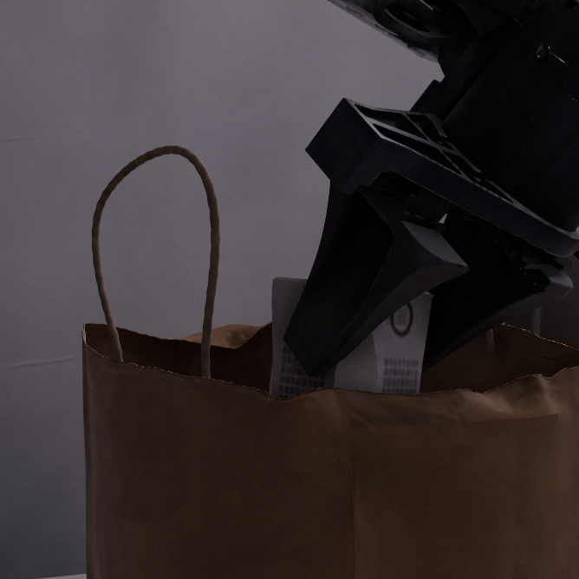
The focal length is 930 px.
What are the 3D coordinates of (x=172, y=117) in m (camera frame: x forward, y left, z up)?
(1.050, 0.132, 0.194)

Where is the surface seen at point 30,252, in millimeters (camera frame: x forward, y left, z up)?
(1016, 286, 41)

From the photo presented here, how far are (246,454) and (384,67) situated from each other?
869mm

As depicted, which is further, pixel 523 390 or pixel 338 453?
pixel 523 390

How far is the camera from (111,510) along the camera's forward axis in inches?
15.83

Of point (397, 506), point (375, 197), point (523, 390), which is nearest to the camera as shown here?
point (375, 197)

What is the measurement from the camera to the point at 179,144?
1.056 meters

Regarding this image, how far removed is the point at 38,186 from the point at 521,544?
30.65 inches

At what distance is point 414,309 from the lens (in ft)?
1.140

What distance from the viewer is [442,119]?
326 millimetres

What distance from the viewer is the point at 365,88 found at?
111.6cm

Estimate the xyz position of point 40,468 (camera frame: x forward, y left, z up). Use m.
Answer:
(1.042, 0.284, -0.204)

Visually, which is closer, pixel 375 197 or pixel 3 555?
pixel 375 197

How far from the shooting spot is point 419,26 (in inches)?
13.37

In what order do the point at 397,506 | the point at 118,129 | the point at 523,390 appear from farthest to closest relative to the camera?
the point at 118,129 → the point at 523,390 → the point at 397,506

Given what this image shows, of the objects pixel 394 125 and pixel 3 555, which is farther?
pixel 3 555

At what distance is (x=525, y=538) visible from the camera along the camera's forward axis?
1.180 ft

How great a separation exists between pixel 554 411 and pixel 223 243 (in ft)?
2.461

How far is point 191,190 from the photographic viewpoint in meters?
1.065

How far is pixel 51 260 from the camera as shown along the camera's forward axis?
1.025 metres

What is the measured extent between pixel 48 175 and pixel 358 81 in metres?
0.380

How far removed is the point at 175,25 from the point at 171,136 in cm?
12.2

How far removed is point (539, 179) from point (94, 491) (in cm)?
26.2
